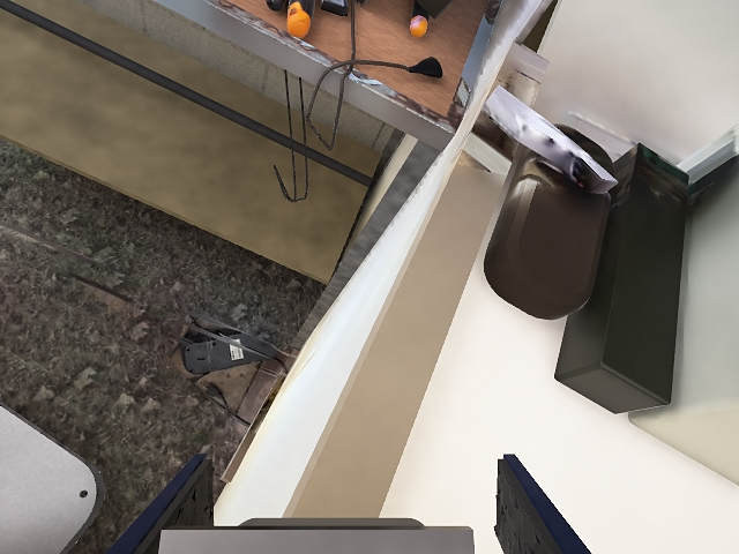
1. How far into the scene is the dark brown rounded slab seen at (546, 281), counting from the camera? Answer in a sentence.
The distance between the lens and the dark brown rounded slab seen at (546, 281) is 37.6 cm.
2. closer one? the spot at pixel (527, 206) / the large orange black screwdriver seen at (297, 10)
Answer in a sentence.
Of the spot at pixel (527, 206) and the large orange black screwdriver seen at (297, 10), nearest the camera position is the spot at pixel (527, 206).
3. If you stretched a string from the large orange black screwdriver seen at (297, 10) straight to the spot at pixel (132, 189), how long would it be? Answer in a sentence.
A straight line from the large orange black screwdriver seen at (297, 10) to the spot at pixel (132, 189) would be 80.4 cm long.
4. I'd like the distance from the camera to the spot at pixel (147, 158). Answer in a sentence.
The picture puts the spot at pixel (147, 158) at a depth of 117.7 cm.
5. Depth to the spot at pixel (61, 100), please. Answer in a sentence.
The spot at pixel (61, 100) has a depth from the camera of 116.6 cm.
6. From the camera's point of view, is the spot at pixel (54, 494) or the spot at pixel (558, 372) farther away? Answer in a sentence.
Between the spot at pixel (558, 372) and the spot at pixel (54, 494), the one lying at greater depth is the spot at pixel (54, 494).
